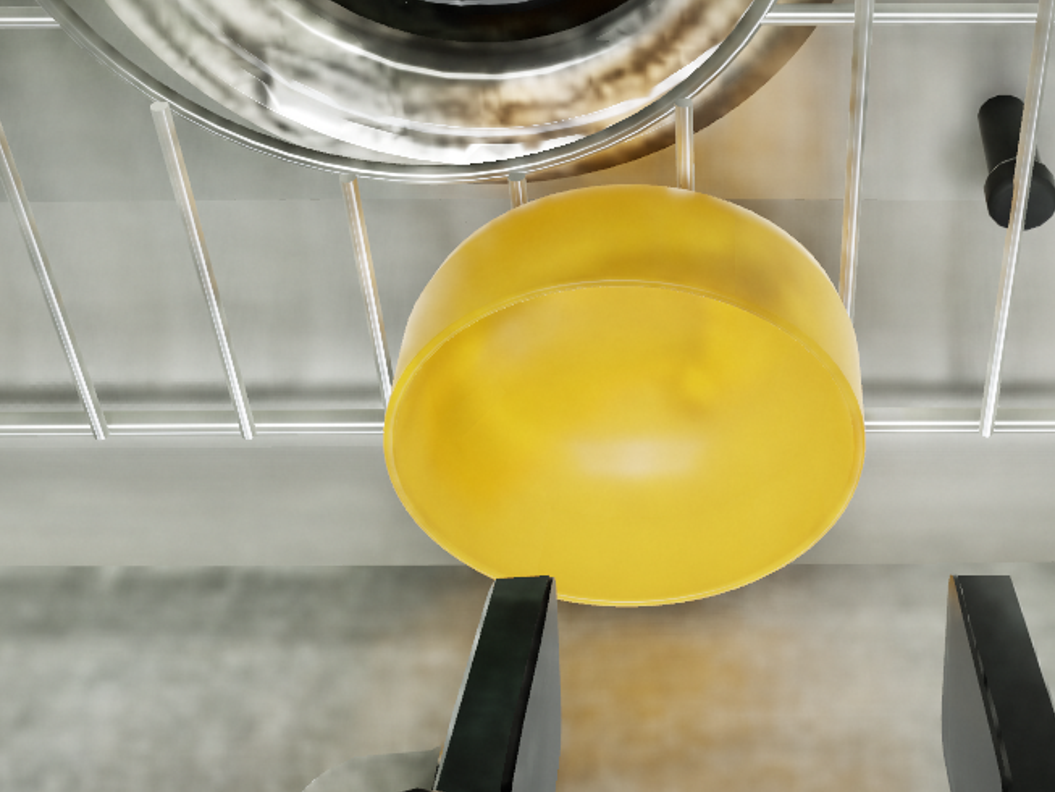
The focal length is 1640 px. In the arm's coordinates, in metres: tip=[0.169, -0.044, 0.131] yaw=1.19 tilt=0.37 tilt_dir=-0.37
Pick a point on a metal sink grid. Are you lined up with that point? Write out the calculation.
Metal sink grid: at (1007, 149)
Spot straight below the gripper: (737, 11)
Gap right in the picture ≈ 0.045 m
Gap up in the picture ≈ -0.014 m
Picture right, in the arm's axes = (cos(yaw), sin(yaw)) = (cos(1.19), sin(1.19)) = (0.372, 0.928)
Picture up, in the arm's axes = (-sin(yaw), cos(yaw)) = (-0.928, 0.372)
Move = gap right * picture right + gap up * picture up = 0.045 * (0.372, 0.928) + (-0.014) * (-0.928, 0.372) = (0.030, 0.037) m
New position = tip + move = (0.169, -0.044) + (0.030, 0.037) = (0.199, -0.007) m
Length of the move = sqrt(0.030^2 + 0.037^2) = 0.048 m
Lined up (within 0.02 m)? 0.048 >= 0.02, so no
